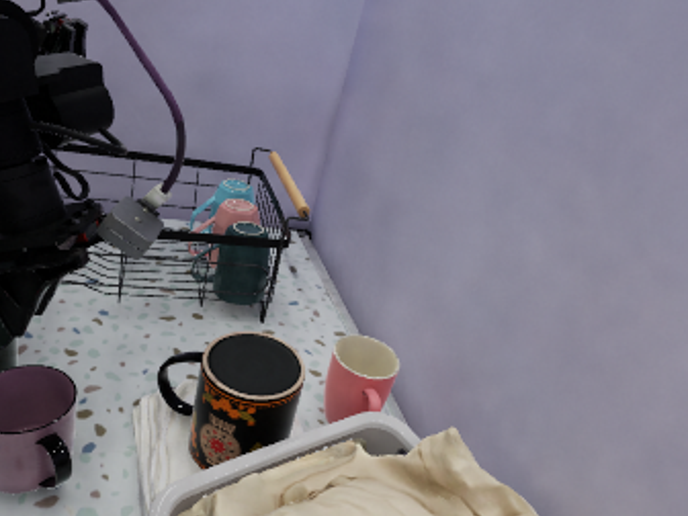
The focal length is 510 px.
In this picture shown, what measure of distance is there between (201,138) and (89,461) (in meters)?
0.671

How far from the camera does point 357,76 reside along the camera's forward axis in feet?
3.207

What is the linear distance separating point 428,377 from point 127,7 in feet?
2.592

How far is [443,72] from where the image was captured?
2.291 ft

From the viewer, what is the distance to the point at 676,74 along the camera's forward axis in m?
0.400

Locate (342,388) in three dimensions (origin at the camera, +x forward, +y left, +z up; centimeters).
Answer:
(60.6, 0.4, -15.2)

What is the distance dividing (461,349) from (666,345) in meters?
0.248

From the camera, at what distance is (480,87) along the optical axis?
621 millimetres

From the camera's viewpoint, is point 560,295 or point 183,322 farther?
point 183,322

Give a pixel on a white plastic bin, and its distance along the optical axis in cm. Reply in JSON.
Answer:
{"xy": [179, 496], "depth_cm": 39.7}

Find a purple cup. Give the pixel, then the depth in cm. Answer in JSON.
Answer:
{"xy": [41, 416], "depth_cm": 52.3}

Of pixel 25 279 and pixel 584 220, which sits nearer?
pixel 25 279

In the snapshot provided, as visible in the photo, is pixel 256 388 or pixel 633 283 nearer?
pixel 633 283

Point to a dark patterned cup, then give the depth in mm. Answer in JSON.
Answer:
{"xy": [244, 381], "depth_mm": 474}

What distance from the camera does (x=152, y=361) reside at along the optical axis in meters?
0.668

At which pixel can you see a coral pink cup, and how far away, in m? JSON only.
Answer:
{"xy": [359, 390], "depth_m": 0.599}

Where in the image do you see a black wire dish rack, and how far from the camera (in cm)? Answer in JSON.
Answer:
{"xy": [281, 170], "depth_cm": 86.2}

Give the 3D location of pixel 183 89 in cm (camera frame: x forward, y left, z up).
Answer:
(95.6, 31.1, 32.4)

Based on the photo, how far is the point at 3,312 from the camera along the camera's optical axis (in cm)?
43.7

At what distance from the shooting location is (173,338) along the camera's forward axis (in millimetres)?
718

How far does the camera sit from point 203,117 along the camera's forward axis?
3.258 ft

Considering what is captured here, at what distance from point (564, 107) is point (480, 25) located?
0.196 meters
